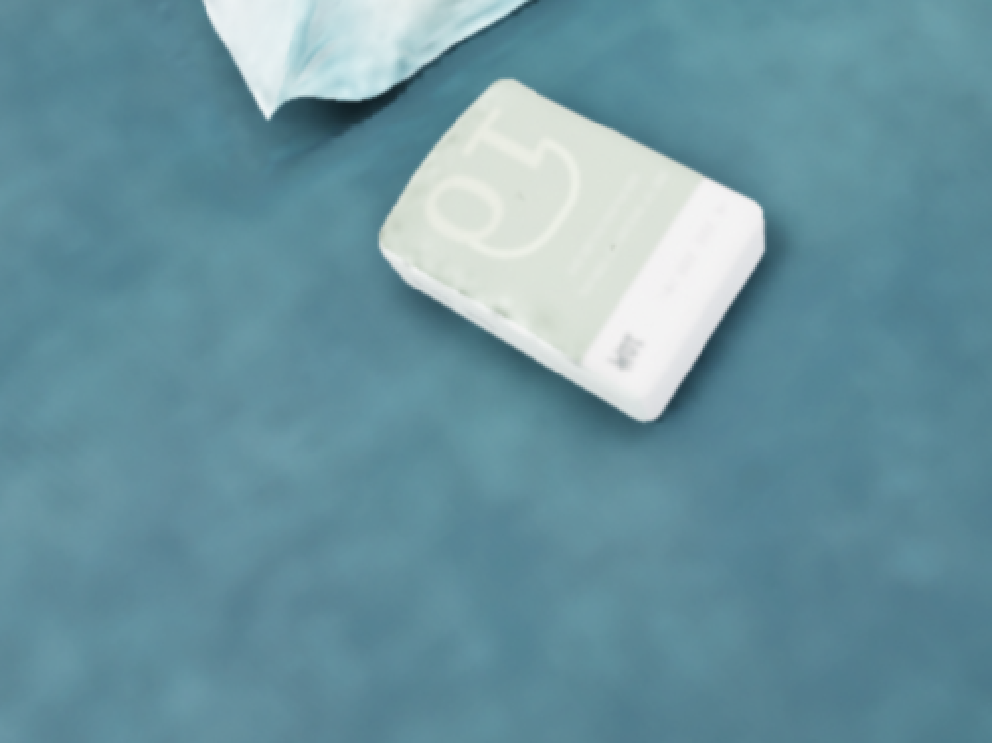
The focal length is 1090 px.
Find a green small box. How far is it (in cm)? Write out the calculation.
Position in the image: (520, 216)
Endpoints: (430, 152), (718, 323)
Apparent size = √((718 - 430)² + (323 - 152)²) = 335 px
Actual size ≈ 7.5 cm
Depth = focal length × actual size / apparent size = 1090 × 7.5 / 335 = 24.4 cm
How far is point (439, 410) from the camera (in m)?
0.250
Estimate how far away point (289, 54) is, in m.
0.252
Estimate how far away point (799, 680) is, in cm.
22.1
